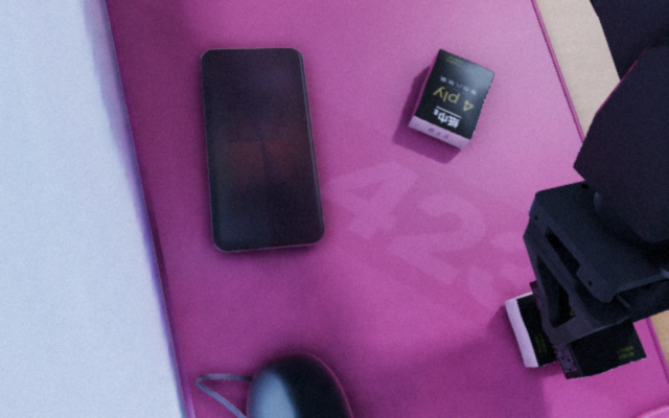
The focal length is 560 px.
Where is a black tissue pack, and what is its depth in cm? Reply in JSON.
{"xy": [452, 94], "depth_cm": 42.0}
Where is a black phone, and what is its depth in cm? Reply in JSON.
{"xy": [243, 85], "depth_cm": 40.6}
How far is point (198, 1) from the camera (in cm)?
43.3
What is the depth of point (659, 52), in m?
0.215
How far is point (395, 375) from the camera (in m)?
0.374
